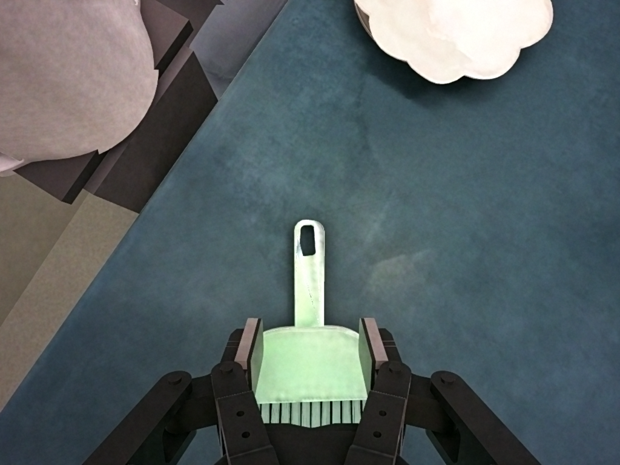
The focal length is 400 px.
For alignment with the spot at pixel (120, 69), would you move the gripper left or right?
left

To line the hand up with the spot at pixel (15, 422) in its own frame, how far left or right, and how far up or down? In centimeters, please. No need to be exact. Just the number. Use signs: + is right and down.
-21, 11

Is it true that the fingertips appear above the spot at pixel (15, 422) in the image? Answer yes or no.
yes

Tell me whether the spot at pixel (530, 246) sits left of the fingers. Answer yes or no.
no

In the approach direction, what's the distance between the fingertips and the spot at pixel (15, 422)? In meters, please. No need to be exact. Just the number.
0.06

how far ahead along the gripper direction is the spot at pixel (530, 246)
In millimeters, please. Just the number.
116

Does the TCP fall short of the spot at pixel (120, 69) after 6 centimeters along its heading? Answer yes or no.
yes

